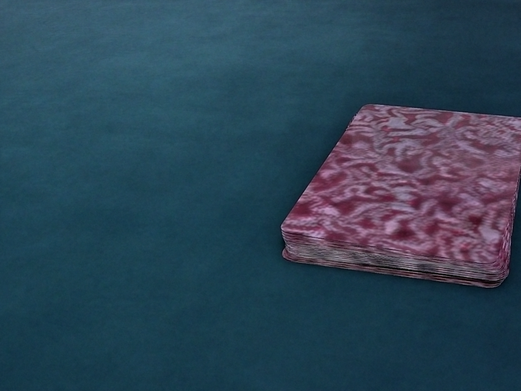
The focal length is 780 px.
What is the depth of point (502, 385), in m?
0.16
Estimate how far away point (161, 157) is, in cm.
26.6
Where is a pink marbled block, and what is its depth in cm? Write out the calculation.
Position in the image: (384, 217)
Edges: (312, 178), (516, 204)
Size in pixels = sqrt((516 - 312)^2 + (204 - 178)^2) = 206 px
Actual size ≈ 5.8 cm
Depth = focal length * actual size / size in pixels = 780 * 5.8 / 206 = 22.0 cm
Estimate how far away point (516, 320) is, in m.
0.18
